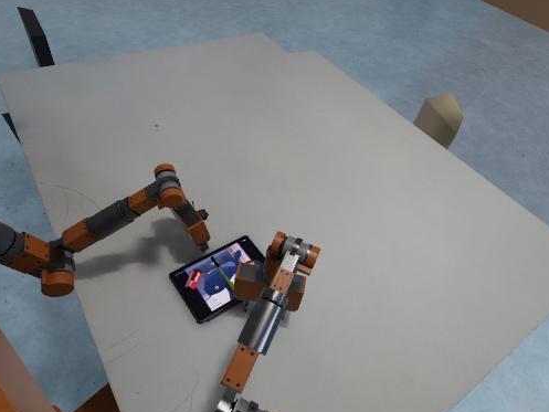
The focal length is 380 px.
Please determine whether the spot at pixel (31,249) is closer to the camera than the tablet seen at (212,302).
yes
Please determine whether the spot at pixel (145,162) is closer to the camera than the spot at pixel (261,303).
no
Please determine whether the spot at pixel (189,185) is closer to the camera than the spot at pixel (383,117).
yes
Please determine whether the spot at pixel (321,351) is closer to the camera than the spot at pixel (275,54).
yes
Estimate the real-world distance between the spot at pixel (383,117) and the spot at pixel (261,303).
1.240 m
